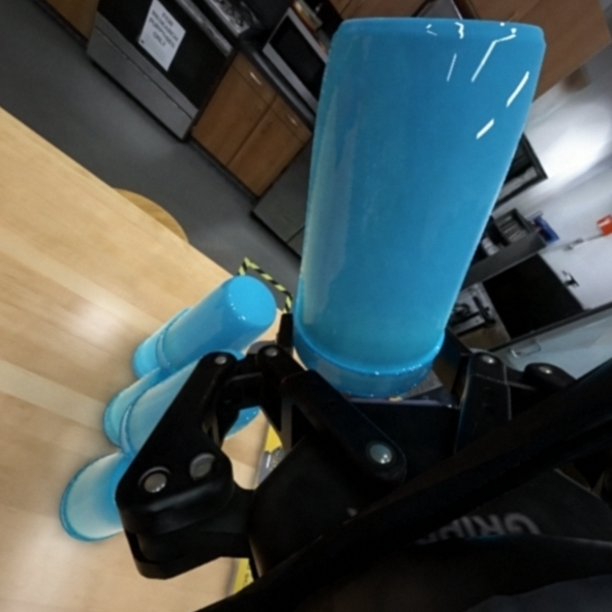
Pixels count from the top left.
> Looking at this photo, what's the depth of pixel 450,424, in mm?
Pixel 450,424 sits about 85 millimeters away.
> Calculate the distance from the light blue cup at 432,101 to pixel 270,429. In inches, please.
The distance is about 18.5 inches.
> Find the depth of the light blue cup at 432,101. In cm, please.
I'd say 6.1 centimeters.
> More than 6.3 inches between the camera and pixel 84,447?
Yes
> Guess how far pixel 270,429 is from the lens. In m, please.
0.458 meters or so.
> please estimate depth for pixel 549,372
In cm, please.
Close to 10.7 centimeters.
